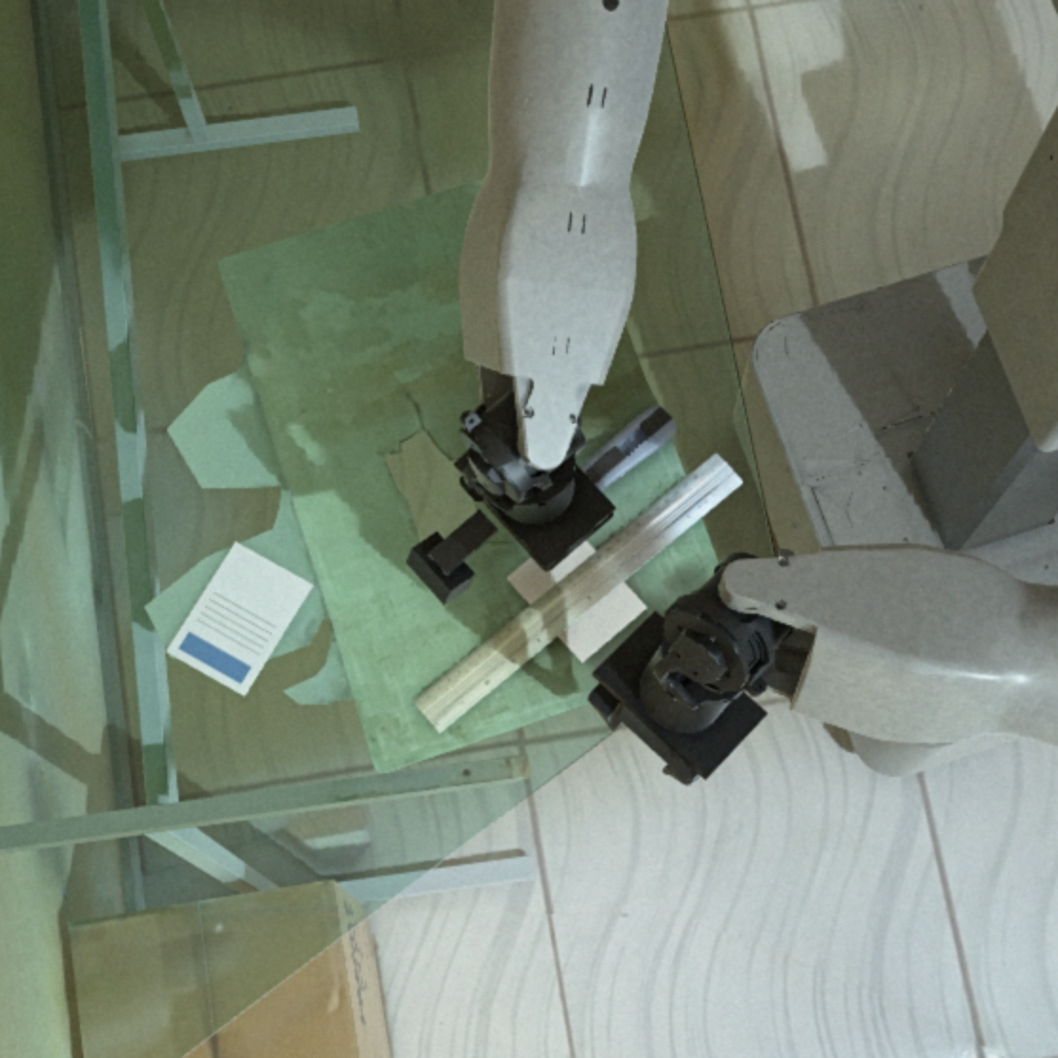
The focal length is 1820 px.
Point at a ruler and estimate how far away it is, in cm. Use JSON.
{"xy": [608, 570], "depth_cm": 138.9}
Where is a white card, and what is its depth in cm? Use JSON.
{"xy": [599, 627], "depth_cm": 138.1}
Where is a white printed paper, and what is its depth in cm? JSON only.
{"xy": [247, 604], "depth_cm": 138.8}
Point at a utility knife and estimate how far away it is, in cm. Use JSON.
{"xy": [658, 434], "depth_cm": 141.1}
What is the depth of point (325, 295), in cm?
145.1
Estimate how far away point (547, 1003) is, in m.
2.037
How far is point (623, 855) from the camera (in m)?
2.078
